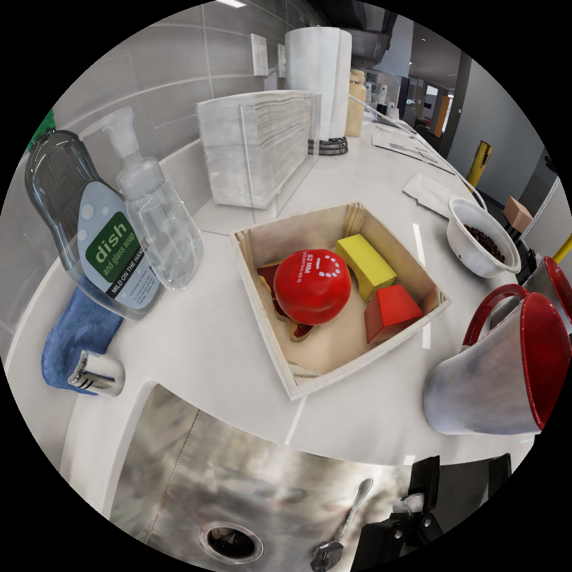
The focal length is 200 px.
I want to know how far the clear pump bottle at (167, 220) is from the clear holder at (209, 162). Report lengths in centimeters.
7.2

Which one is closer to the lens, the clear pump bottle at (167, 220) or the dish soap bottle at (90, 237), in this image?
dish soap bottle

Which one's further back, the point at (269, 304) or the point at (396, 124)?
point at (396, 124)

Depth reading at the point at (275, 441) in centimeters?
12.3

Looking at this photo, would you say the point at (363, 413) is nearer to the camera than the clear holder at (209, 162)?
yes

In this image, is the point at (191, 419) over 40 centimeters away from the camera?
no

